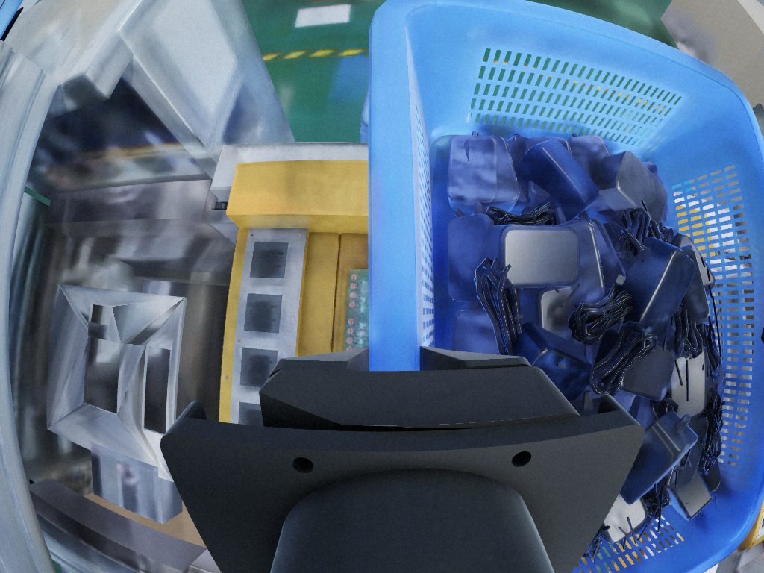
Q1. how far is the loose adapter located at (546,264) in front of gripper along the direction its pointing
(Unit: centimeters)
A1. 4.5 cm

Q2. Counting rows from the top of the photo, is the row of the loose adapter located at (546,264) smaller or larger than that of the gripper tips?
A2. smaller

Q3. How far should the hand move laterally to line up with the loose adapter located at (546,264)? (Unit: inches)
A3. right 3.7 in

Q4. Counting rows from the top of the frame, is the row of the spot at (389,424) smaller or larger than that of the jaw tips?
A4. larger

